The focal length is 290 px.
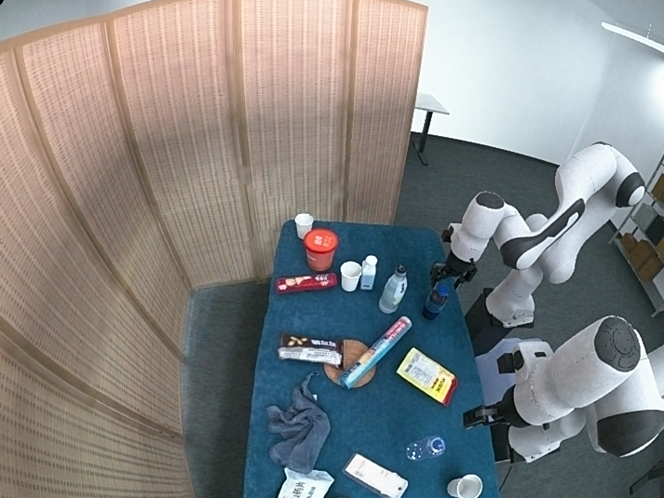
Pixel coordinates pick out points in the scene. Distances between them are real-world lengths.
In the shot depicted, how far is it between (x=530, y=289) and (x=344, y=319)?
64.1cm

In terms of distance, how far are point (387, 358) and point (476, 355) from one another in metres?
0.579

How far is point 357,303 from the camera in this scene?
0.969m

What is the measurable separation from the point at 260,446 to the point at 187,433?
0.928 metres

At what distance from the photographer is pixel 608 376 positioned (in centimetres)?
17.3

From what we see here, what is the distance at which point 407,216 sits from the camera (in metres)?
2.549

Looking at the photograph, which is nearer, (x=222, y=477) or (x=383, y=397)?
(x=383, y=397)

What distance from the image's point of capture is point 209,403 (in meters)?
1.322

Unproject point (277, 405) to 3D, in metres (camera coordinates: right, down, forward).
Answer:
(-0.152, 0.433, 0.710)

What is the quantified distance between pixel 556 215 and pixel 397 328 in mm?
567

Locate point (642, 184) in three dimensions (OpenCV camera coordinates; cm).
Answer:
(77.5, -16.6, 40.6)

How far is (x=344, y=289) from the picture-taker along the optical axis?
1007 millimetres

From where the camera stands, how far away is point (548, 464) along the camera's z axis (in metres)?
1.043

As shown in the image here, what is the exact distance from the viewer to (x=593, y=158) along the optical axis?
463mm

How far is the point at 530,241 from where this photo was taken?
545 mm

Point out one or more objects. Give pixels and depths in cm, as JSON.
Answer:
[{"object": "grey cloth", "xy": [307, 443], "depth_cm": 62.3}, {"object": "white flat package", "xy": [361, 464], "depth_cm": 59.7}, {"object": "white cup", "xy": [349, 271], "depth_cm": 101.0}, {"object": "dark bottle", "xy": [433, 301], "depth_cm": 86.5}, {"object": "white snack bag", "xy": [291, 496], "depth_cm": 50.4}, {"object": "brown snack bag", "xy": [332, 354], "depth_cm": 80.3}]

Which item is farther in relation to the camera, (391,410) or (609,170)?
(391,410)
